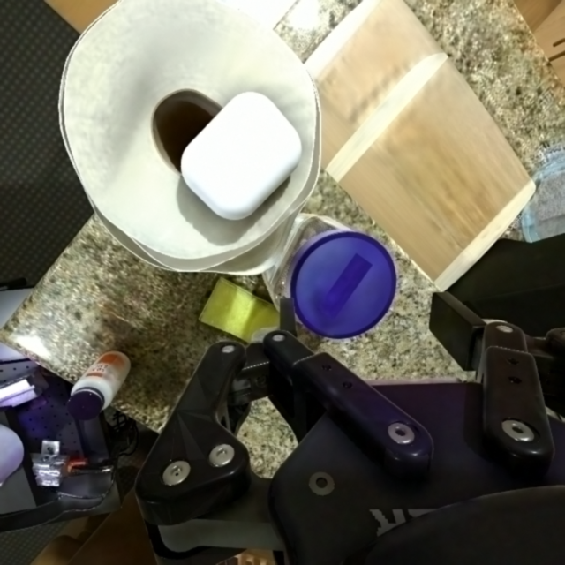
Between the white pill bottle located at column 94, row 380 and the point at column 153, row 509, which is nearer the lens? the point at column 153, row 509
depth from camera for the point at column 459, row 496 6.1cm
Is the camera more than 3.2cm away from the point at column 332, row 508? yes
